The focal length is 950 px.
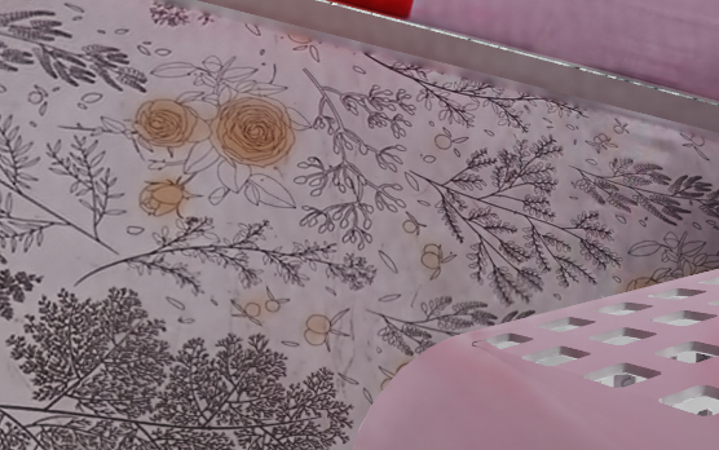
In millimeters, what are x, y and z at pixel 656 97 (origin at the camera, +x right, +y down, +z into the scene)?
(183, -79, 564)

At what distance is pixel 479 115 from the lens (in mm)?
514

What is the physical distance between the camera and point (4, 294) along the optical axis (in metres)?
0.427

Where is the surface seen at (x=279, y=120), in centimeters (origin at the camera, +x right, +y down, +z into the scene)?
(-3.8, -5.2, 48.8)

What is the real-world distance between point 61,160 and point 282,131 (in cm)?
10.1

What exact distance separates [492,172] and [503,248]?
0.145 feet

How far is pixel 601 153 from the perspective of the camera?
0.521 m

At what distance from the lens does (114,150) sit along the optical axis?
0.464 meters

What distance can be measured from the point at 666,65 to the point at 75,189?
341 millimetres

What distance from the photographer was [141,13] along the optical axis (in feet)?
1.632

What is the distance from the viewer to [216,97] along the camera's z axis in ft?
1.596

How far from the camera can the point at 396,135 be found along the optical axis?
49.9 cm

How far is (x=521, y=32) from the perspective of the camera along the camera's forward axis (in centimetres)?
55.4

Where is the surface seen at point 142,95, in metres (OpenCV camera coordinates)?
(-0.101, -0.062, 0.479)

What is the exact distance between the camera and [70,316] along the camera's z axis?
0.428m
